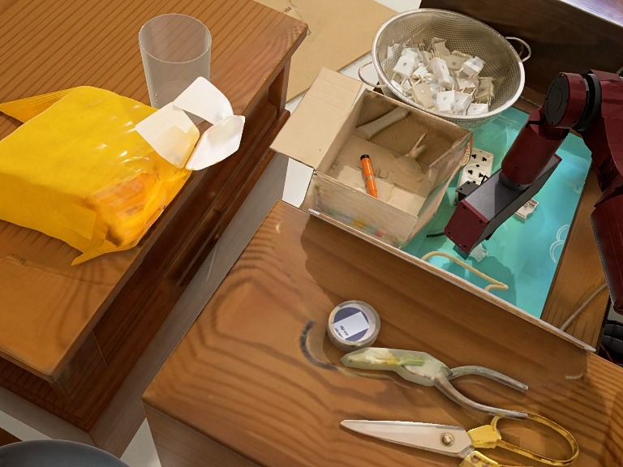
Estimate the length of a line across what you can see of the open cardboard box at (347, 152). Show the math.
Actual span ≈ 24.9 cm
Edges: (284, 124), (443, 195)
Apparent span = √((443 - 284)² + (195 - 124)²) = 174 px
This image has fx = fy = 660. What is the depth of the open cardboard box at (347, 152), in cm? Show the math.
Depth = focal length · actual span / apparent span = 660 · 24.9 / 174 = 94.4 cm
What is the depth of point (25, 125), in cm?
69.5
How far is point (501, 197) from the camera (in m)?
0.80
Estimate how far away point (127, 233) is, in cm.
67.0
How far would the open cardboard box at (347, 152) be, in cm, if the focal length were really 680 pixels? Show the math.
Depth = focal length · actual span / apparent span = 680 · 24.9 / 174 = 97.3 cm
